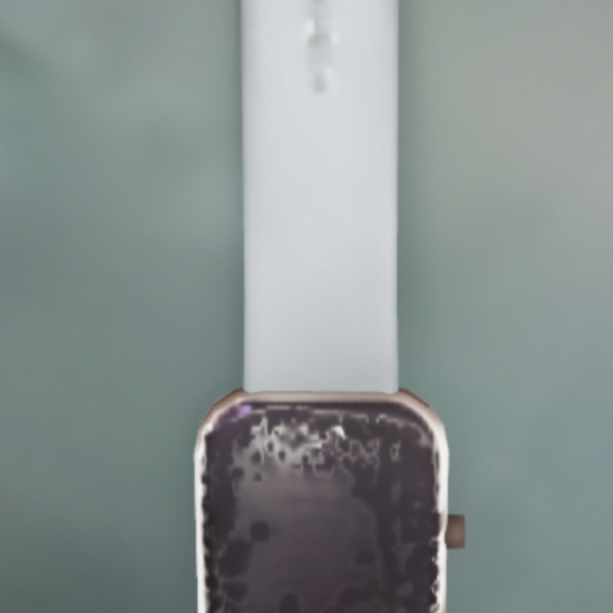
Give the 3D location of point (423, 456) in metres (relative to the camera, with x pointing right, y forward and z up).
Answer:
(0.016, 0.154, -0.020)

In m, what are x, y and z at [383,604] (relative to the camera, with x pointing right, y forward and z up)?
(0.011, 0.157, -0.042)

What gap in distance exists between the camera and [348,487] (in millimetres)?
155

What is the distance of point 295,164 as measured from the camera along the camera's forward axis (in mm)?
153

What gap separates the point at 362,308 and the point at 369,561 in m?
0.04

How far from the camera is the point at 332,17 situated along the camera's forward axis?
0.15 m

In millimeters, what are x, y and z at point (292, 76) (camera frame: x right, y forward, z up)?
(-2, 152, 30)

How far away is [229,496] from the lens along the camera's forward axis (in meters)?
0.16

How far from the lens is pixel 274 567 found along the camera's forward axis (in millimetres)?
157

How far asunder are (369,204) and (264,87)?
0.068 feet

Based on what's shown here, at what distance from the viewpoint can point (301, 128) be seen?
153 mm

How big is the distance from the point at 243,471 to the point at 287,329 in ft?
0.07

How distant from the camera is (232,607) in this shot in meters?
0.16

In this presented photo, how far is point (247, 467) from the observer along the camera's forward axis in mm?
155

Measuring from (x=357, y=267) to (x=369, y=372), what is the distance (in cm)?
1.4

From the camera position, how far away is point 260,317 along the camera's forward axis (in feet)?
0.51

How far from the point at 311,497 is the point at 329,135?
49mm
